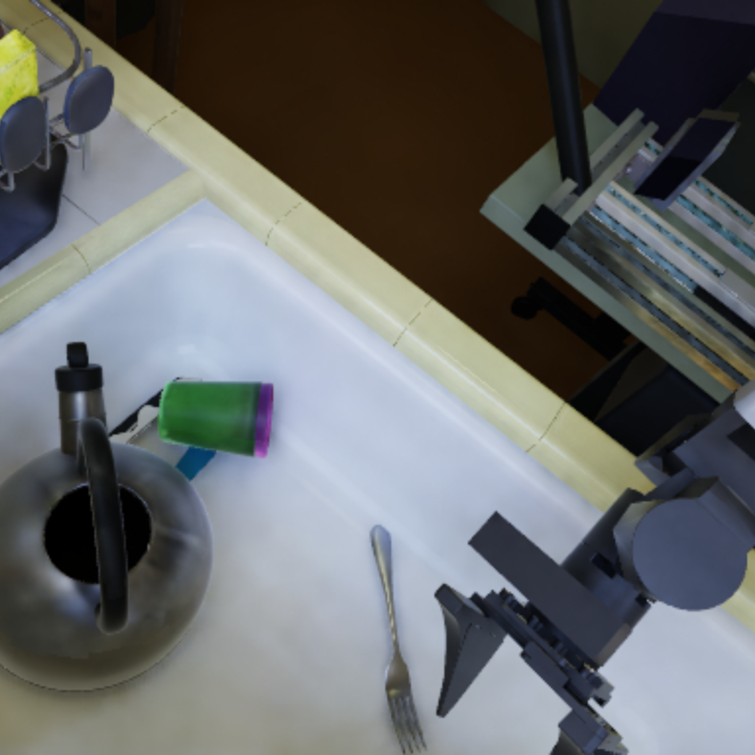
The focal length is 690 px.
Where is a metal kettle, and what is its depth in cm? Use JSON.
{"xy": [54, 598], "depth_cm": 46.9}
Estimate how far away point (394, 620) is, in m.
0.660
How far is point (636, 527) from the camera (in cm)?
36.4
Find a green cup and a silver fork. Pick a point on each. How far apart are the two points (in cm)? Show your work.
Green cup: pixel (264, 425), depth ≈ 63.6 cm
Silver fork: pixel (398, 687), depth ≈ 63.7 cm
Difference in the image plane ≈ 27.1 cm
Depth difference = 63.7 - 63.6 = 0.1 cm
Straight-line distance = sqrt(difference in the image plane^2 + depth difference^2) = sqrt(27.1^2 + 0.1^2) = 27.1 cm
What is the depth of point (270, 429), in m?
0.708
